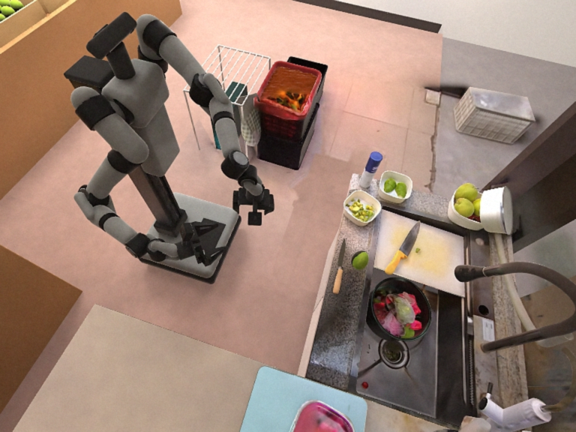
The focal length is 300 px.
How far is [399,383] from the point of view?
3.691 feet

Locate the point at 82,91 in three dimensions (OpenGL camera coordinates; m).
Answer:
(-0.579, 0.350, -0.847)

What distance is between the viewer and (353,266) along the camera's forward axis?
3.563 feet

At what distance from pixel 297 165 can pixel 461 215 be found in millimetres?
1358

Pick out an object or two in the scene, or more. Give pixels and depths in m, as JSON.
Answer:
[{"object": "cream hose", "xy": [520, 309], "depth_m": 0.944}, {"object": "red container", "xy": [275, 94], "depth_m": 2.040}, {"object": "white cutting board", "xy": [433, 256], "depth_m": 1.191}, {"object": "yellow-green mango", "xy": [469, 190], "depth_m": 1.194}]

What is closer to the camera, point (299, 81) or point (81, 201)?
point (81, 201)

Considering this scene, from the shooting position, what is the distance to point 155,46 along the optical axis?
92.0 cm

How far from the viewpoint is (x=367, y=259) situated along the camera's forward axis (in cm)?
107.5

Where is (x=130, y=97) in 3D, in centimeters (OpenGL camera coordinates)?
(-46.8, 35.2, -88.9)

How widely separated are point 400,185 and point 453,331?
1.974 feet

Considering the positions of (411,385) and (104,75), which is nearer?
(104,75)

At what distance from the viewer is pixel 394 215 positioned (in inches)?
49.35

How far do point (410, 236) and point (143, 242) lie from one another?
981mm

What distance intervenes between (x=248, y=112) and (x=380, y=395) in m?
1.752

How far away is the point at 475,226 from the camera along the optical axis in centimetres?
119.8

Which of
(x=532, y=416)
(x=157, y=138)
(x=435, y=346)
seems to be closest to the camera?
(x=532, y=416)

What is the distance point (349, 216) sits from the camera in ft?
3.926

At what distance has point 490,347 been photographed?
946 millimetres
